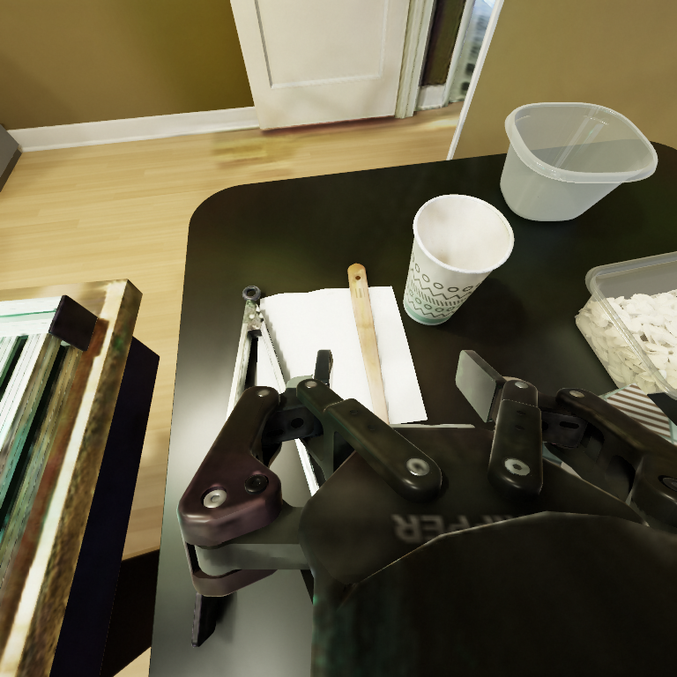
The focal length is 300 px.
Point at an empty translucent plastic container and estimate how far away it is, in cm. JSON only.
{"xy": [544, 185], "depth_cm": 36.1}
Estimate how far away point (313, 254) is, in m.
0.40
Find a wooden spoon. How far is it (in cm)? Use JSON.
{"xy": [360, 271], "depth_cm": 37.3}
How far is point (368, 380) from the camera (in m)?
0.31
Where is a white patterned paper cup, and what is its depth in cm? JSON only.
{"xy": [443, 242], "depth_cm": 32.0}
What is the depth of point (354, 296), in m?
0.35
